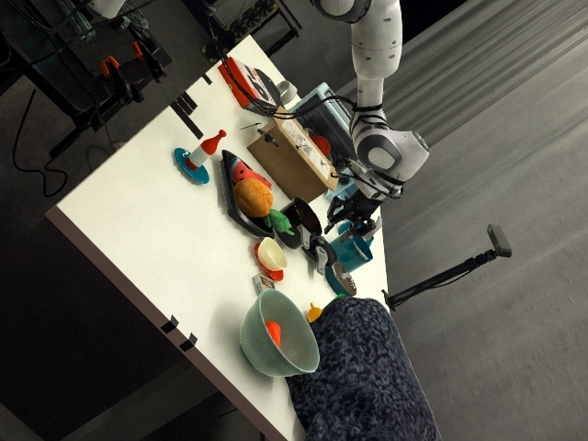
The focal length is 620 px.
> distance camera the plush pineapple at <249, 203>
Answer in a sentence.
From the lens, the plush pineapple at <249, 203> is about 141cm away.
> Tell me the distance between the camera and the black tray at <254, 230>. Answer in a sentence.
Measured from the camera, the black tray at <254, 230> is 141cm away.
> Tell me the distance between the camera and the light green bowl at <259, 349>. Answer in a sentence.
In camera coordinates, the light green bowl at <259, 349> has a depth of 104cm.
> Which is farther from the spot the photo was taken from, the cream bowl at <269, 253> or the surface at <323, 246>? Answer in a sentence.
Depth comparison of the cream bowl at <269, 253> and the surface at <323, 246>: the farther is the surface at <323, 246>.
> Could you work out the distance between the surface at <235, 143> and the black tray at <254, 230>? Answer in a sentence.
Taking depth into account, the surface at <235, 143> and the black tray at <254, 230> are 36cm apart.
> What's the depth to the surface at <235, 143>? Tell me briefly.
The surface at <235, 143> lies at roughly 168cm from the camera.
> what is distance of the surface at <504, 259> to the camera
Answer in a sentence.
The camera sees the surface at <504, 259> at a depth of 220cm.
